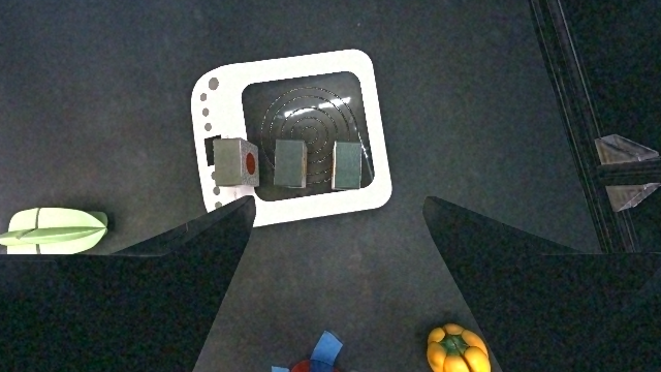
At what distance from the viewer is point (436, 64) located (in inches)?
9.60

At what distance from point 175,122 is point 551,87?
421 mm

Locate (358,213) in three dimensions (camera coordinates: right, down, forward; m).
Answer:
(0.031, 0.030, 0.236)

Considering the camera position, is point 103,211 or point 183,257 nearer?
point 183,257

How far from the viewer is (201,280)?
0.069m

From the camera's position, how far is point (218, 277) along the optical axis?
78 mm

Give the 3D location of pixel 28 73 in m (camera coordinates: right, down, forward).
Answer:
(-0.323, -0.120, 0.232)

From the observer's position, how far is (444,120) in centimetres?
24.2

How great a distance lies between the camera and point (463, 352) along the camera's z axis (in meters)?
0.197

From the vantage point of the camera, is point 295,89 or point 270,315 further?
point 270,315

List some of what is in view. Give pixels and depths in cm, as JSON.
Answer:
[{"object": "bell pepper", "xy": [439, 342], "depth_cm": 21.1}, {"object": "green star fruit", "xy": [24, 224], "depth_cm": 19.6}]

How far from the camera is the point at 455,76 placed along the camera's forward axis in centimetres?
24.4

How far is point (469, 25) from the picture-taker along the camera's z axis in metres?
0.246

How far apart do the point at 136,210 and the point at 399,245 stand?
0.283 meters

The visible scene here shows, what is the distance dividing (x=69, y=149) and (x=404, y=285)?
38.6cm

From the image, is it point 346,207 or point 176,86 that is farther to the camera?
point 176,86

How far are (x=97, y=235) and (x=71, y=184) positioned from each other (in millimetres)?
71

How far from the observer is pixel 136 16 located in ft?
0.777
